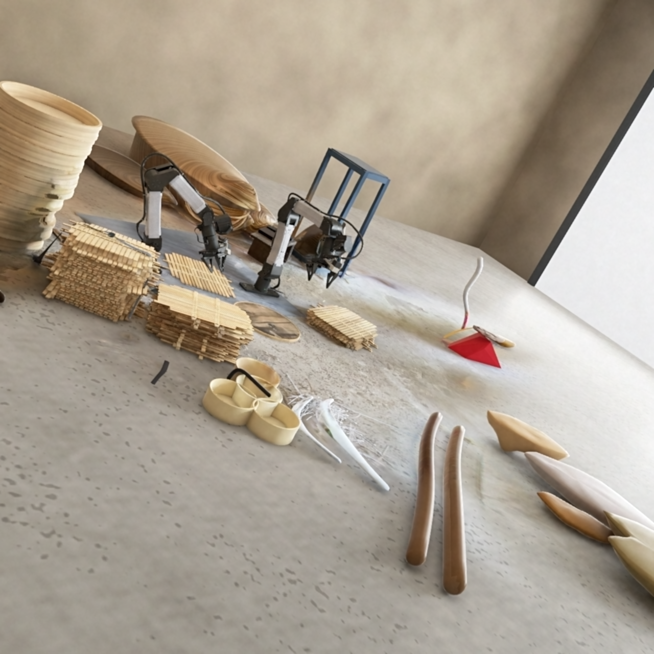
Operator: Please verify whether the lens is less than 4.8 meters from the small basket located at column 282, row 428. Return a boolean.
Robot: True
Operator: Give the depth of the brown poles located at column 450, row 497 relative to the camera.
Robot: Depth: 2.44 meters.
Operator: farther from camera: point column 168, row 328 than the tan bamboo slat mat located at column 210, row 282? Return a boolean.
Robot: False
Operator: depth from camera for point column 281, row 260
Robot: 3.45 meters or so.
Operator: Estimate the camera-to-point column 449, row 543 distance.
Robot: It's about 2.19 meters away.
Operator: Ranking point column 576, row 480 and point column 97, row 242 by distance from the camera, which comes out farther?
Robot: Point column 576, row 480 is more distant.
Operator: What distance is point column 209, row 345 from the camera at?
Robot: Roughly 2.64 meters.
